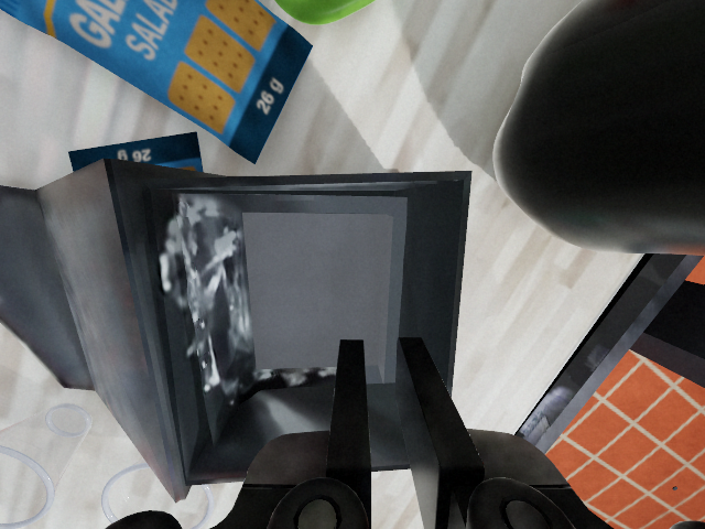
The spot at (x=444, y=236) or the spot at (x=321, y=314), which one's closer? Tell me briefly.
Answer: It's the spot at (x=444, y=236).
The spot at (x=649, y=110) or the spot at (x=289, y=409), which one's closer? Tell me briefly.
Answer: It's the spot at (x=649, y=110).
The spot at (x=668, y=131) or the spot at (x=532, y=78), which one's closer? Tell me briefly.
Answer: It's the spot at (x=668, y=131).
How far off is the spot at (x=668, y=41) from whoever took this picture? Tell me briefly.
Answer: The depth is 2.4 inches.
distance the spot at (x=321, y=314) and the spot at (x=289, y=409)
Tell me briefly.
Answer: Straight line: 1.9 inches.
